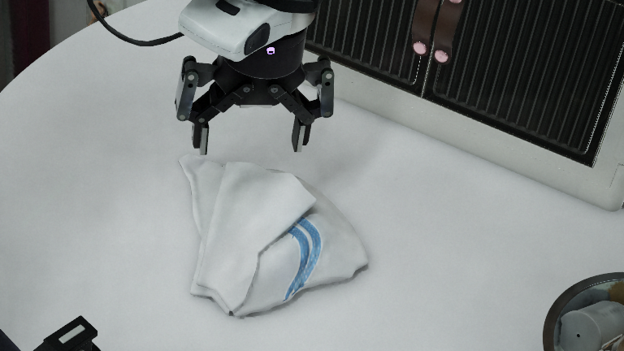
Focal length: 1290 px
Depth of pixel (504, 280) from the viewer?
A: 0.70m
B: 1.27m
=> B
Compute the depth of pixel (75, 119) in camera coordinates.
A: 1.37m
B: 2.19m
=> A
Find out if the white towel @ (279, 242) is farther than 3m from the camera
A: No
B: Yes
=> A
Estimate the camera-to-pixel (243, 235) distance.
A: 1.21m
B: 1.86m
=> A
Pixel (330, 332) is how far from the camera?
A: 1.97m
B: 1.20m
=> B
